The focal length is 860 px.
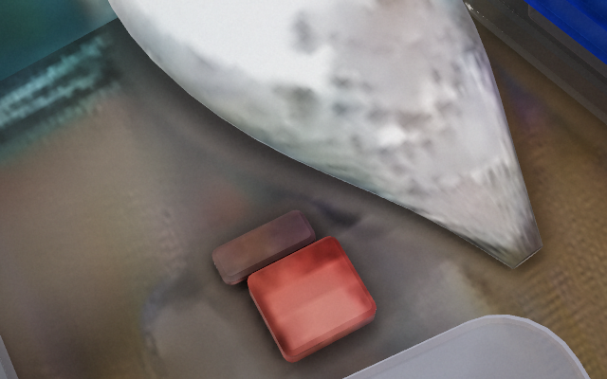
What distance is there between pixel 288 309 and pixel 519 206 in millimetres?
109

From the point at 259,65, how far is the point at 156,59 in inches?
2.02

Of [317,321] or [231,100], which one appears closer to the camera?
[317,321]

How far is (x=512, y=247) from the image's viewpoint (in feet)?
1.195

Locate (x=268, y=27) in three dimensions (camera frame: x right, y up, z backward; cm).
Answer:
(-1.5, 6.9, -36.4)

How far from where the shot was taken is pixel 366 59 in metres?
0.365

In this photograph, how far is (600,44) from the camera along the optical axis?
1.211 feet

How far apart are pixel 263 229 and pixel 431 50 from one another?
4.20 inches

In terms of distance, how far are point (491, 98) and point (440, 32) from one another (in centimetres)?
3.7

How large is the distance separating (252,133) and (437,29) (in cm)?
9.3

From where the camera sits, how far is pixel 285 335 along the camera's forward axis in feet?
1.127

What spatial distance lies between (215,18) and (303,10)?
1.48 inches

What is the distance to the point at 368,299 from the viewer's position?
0.350 m

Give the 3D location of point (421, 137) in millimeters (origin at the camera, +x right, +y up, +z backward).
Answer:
(50, 22, -365)

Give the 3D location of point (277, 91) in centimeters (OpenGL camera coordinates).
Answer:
(-1.1, 4.2, -36.4)

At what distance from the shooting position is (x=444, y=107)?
369 mm

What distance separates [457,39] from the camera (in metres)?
0.380

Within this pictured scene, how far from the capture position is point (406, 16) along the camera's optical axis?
373mm

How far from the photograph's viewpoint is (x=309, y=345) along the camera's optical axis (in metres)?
0.343
